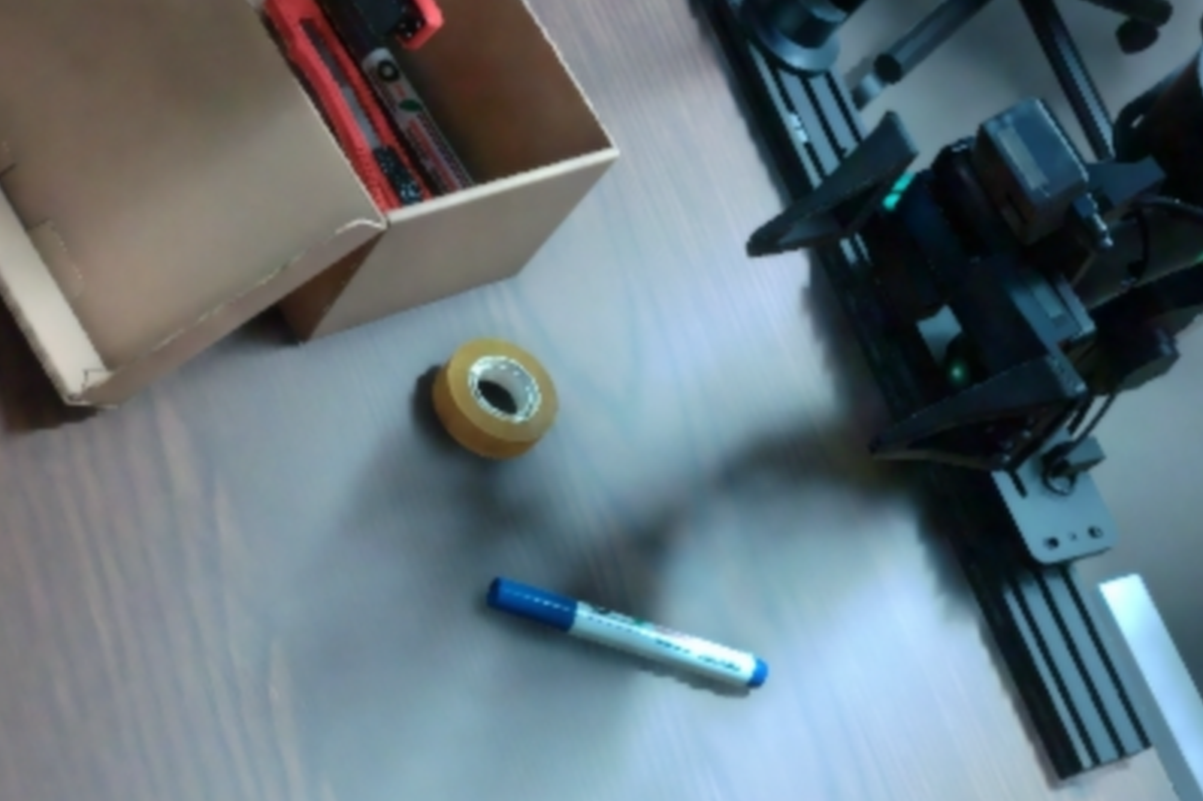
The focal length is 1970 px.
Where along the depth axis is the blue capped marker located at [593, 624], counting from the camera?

34.5 in.

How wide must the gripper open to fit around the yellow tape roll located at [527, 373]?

2.1 in.

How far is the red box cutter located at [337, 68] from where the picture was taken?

37.2 in.

